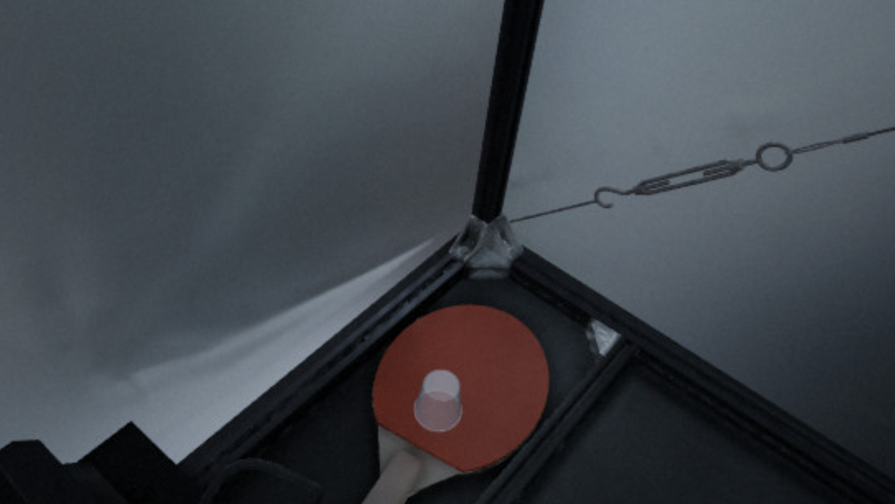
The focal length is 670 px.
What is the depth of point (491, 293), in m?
0.622
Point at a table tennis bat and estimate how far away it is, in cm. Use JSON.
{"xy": [474, 334], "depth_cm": 56.7}
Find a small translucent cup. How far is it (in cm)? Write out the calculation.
Pixel: (445, 399)
Endpoints: (438, 370), (438, 431)
Size in the image = 431 − 370 = 61 px
Physical size ≈ 4.7 cm
Depth = focal length × physical size ÷ size in the image = 670 × 4.7 ÷ 61 = 51.6 cm
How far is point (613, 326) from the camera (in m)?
0.583
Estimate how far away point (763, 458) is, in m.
0.538
